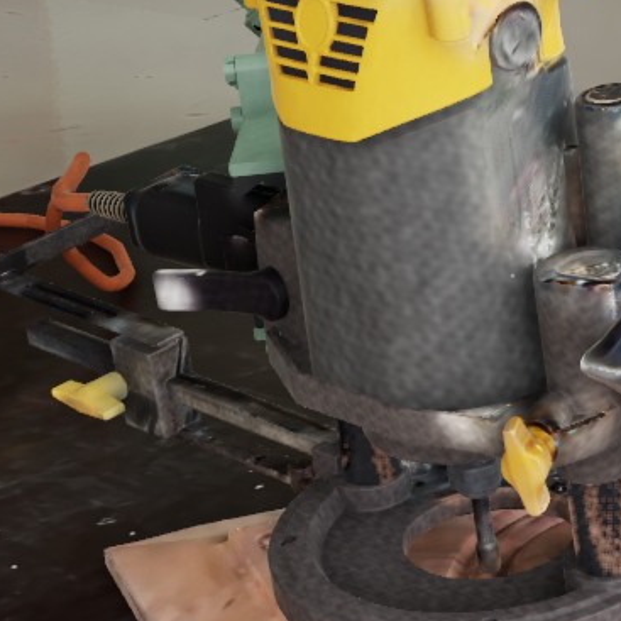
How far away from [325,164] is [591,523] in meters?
0.149

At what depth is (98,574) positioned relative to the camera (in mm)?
1039

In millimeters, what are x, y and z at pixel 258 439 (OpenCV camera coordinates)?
(-23, 57, 1153)

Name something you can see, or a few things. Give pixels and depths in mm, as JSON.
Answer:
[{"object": "cord", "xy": [71, 200], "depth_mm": 1054}]

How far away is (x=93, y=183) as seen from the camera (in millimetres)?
1547

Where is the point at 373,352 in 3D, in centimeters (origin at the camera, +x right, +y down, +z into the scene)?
(2.1, 1.4, 84.6)

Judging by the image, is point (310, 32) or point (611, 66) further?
point (611, 66)

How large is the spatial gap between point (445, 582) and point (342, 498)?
0.072 metres

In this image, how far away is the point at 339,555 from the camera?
922 mm

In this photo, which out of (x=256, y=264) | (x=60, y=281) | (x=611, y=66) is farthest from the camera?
(x=611, y=66)

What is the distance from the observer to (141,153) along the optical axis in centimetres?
159.8

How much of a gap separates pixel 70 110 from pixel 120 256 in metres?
0.428

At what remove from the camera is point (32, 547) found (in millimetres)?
1070

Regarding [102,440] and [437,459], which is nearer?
[437,459]

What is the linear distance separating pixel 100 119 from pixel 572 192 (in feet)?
3.158

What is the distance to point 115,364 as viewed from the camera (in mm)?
1049

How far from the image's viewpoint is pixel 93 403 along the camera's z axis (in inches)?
40.61

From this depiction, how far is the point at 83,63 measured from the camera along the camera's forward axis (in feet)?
6.296
